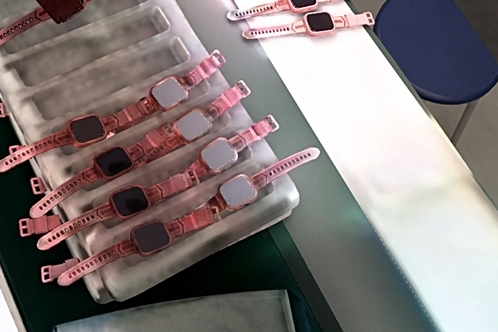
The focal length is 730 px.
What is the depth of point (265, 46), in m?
1.223
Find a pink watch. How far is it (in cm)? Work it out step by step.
Pixel: (190, 125)
Endpoints: (182, 115), (196, 139)
Span in the image = √((196 − 182)² + (139 − 115)²) = 28 px
Real span ≈ 4.3 cm
Distance = focal length × real span / span in the image = 730 × 4.3 / 28 = 112.1 cm
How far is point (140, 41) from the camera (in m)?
1.112
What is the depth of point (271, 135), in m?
1.156
